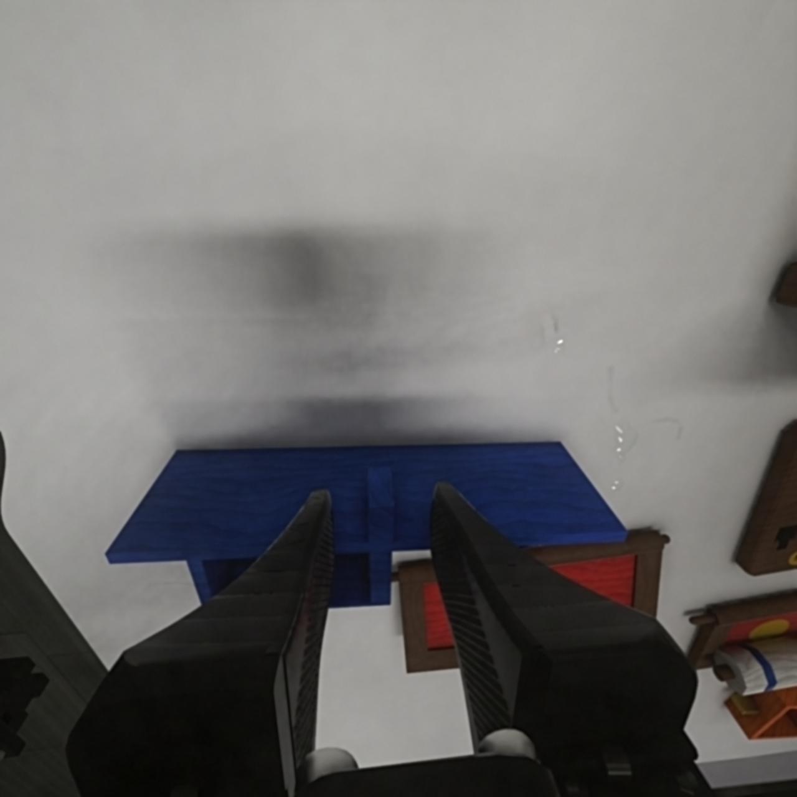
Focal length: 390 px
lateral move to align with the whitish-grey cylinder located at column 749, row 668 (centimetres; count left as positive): -24
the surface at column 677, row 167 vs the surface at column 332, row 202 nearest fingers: surface at column 332, row 202
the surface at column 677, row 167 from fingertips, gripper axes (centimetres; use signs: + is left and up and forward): [-10, +10, +4]
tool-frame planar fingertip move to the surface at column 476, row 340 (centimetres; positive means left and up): [-4, +4]
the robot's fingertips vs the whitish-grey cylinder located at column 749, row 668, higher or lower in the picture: higher
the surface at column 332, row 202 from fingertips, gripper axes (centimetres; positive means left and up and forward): [+1, +9, +4]
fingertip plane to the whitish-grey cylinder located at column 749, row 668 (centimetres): 6
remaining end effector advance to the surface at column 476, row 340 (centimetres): 5
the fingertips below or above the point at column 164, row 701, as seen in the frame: above
